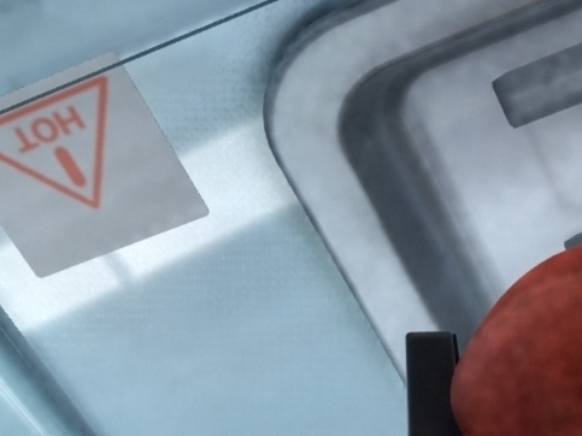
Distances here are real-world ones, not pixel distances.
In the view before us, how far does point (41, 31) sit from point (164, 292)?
2.00 inches

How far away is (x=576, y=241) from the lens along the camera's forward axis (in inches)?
8.68

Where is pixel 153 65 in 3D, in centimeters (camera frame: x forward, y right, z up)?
(19.9, -2.1, 2.4)

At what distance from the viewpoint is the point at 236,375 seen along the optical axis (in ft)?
0.757

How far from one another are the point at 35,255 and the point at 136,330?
2.2 cm

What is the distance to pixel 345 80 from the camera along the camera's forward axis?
193 mm

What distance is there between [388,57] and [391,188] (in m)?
0.027

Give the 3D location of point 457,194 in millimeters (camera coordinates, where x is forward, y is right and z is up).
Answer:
(217, 29, 4)

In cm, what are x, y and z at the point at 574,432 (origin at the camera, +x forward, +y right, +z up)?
(12.3, 2.8, -2.1)

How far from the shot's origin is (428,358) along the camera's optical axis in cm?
15.7

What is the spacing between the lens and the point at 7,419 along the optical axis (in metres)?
0.233

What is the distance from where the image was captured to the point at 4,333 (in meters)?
0.231

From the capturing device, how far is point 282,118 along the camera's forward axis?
7.75 inches

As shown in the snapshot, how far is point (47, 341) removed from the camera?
0.229 metres

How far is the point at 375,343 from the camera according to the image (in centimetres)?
22.5
